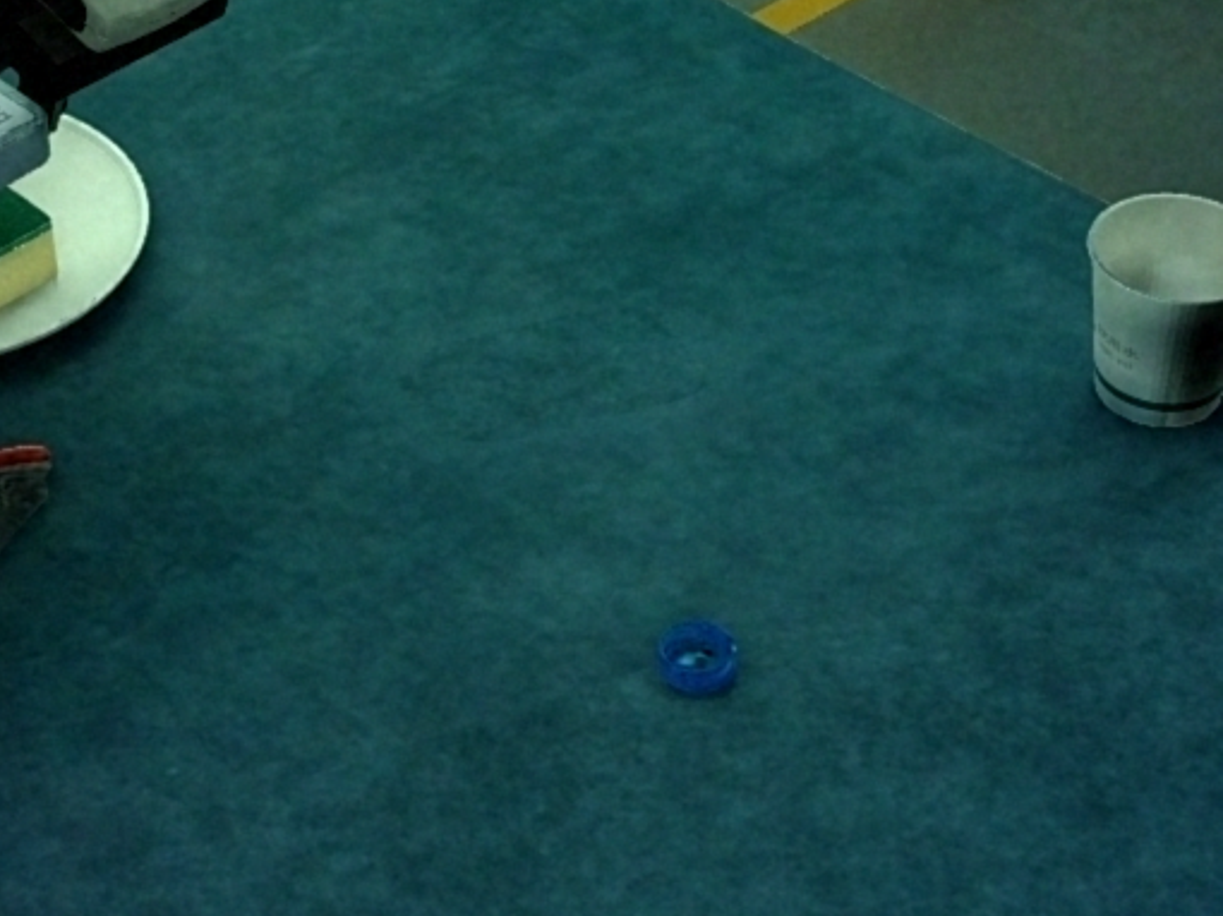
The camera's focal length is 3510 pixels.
Operator: Planning a pinch grasp on the blue bottle cap at x=682, y=646: how wide is it? Tell me briefly.
Robot: The breadth of the blue bottle cap at x=682, y=646 is about 0.03 meters.
Operator: What's the depth to the blue bottle cap at x=682, y=646? Tell me briefly.
Robot: The z-distance from the camera to the blue bottle cap at x=682, y=646 is 1.39 meters.
